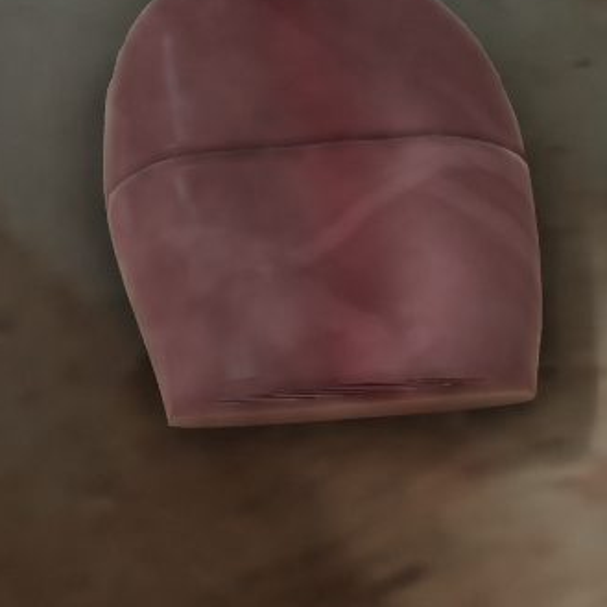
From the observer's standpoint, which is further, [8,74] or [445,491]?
[8,74]

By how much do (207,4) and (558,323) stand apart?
9.7cm

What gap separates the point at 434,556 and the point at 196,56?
0.109 meters

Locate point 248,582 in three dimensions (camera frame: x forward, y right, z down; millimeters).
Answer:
(170, -11, 56)

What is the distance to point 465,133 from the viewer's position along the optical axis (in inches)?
6.63

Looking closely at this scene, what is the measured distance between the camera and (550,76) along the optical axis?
0.206 metres

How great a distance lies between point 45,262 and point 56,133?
32 mm

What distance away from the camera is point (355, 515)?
174 millimetres

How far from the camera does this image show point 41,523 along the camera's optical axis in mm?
176

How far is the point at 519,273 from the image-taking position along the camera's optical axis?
165mm

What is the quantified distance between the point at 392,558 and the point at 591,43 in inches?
5.00

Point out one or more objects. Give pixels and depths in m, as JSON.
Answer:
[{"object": "raw pink meat", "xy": [423, 279], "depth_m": 0.157}]

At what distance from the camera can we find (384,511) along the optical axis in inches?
6.84

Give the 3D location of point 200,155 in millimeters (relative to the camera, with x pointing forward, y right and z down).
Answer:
(167, -19, -27)

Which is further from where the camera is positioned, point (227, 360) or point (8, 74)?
point (8, 74)

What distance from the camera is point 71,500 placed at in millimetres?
177

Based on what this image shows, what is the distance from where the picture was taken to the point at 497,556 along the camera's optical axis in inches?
6.69
